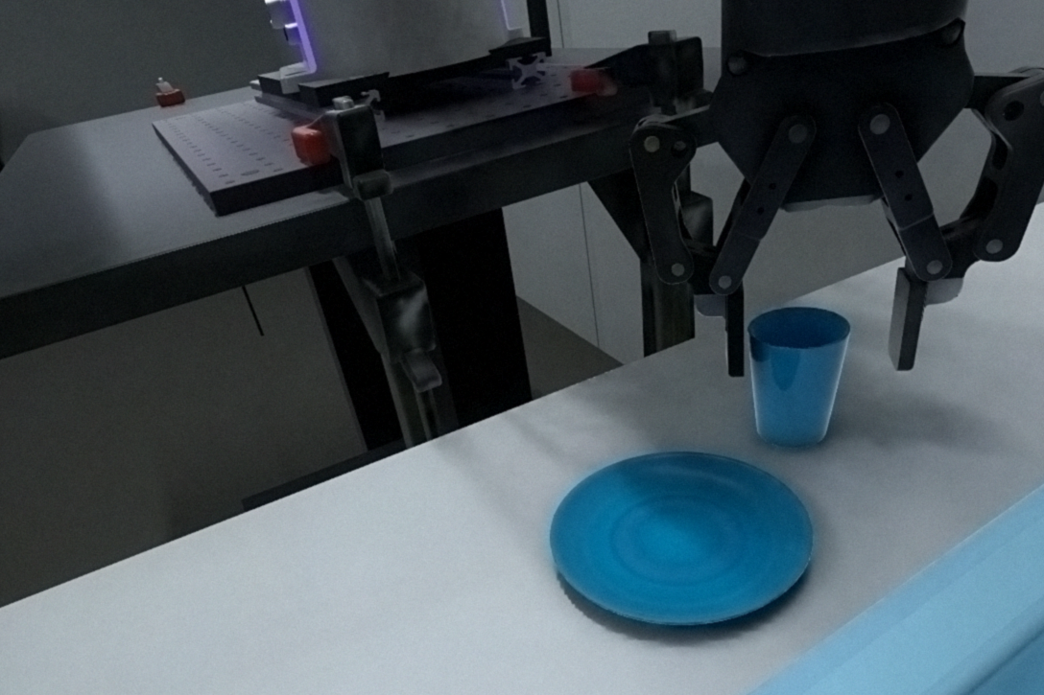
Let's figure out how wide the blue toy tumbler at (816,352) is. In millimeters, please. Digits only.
36
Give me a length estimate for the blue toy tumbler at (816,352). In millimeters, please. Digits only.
63
